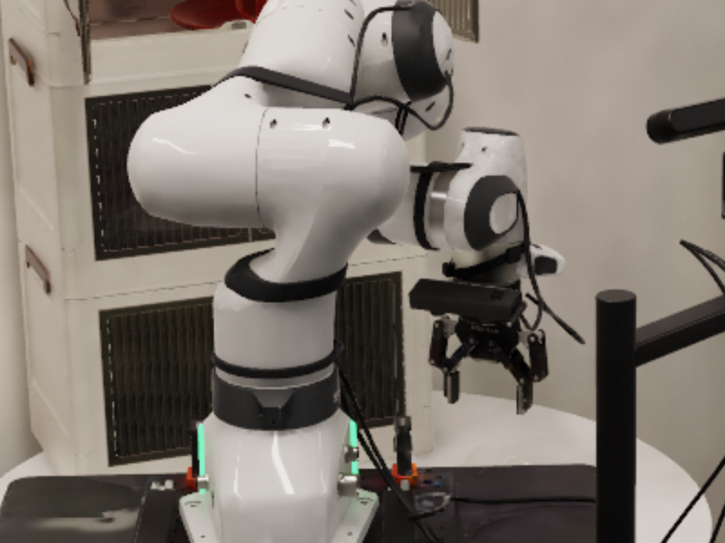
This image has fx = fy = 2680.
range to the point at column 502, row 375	3.8 m
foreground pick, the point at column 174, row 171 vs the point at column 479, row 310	The point at column 174, row 171
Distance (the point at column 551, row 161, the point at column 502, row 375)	0.3 m
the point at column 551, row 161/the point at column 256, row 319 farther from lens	The point at column 551, row 161
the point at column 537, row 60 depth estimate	3.7 m
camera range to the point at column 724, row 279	3.9 m
